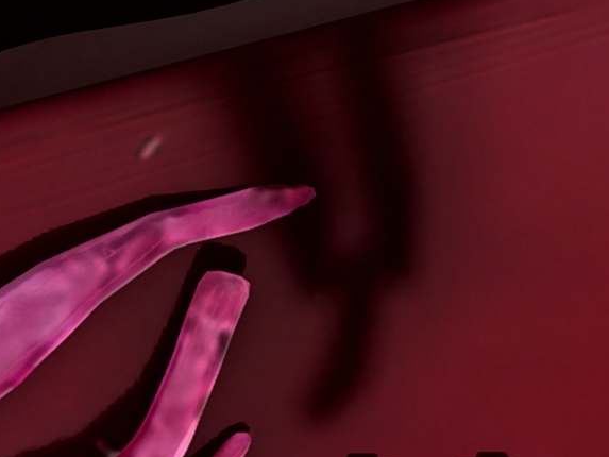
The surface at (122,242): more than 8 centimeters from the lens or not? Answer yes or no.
yes
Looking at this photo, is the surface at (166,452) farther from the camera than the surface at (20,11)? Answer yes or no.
no
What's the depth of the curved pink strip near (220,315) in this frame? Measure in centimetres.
roughly 16.8 centimeters
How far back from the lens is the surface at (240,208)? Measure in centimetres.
roughly 17.0 centimeters
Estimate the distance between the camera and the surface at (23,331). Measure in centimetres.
roughly 16.5 centimeters
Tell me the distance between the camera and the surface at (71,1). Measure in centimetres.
roughly 85.9 centimeters
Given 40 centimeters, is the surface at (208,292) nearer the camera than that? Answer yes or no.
yes
